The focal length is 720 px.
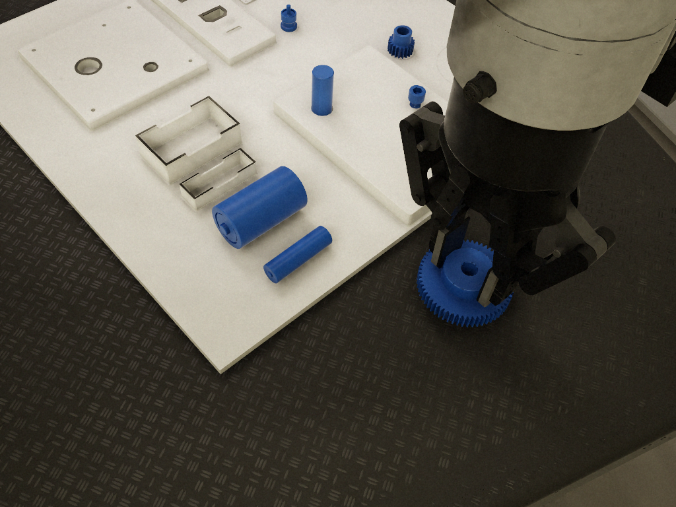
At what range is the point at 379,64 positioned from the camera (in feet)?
1.93

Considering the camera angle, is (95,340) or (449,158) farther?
(95,340)

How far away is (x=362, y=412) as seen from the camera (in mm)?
434

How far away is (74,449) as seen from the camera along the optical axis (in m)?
0.41

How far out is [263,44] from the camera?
24.00 inches

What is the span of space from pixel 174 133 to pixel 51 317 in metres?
0.17

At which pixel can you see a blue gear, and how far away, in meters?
(403, 43), 0.607 meters

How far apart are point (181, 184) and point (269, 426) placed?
0.18 m

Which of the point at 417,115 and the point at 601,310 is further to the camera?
the point at 601,310

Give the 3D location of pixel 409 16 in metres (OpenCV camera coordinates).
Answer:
(0.065, -0.214, 0.650)

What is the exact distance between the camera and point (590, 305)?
487mm

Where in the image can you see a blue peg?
[321,103]

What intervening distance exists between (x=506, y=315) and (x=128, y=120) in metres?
0.32

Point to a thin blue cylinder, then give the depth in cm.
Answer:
[296, 258], 47.4 cm

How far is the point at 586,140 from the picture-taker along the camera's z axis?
322mm

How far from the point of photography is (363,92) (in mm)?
569

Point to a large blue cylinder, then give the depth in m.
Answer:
[243,206], 0.472 m

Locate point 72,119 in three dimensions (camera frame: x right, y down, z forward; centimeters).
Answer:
(-20.4, -10.3, 55.6)

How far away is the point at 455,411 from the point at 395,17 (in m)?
0.37

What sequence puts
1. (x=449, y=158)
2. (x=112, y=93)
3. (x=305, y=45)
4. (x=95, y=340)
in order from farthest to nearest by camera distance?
(x=305, y=45), (x=112, y=93), (x=95, y=340), (x=449, y=158)

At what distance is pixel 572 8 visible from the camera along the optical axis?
0.842 feet
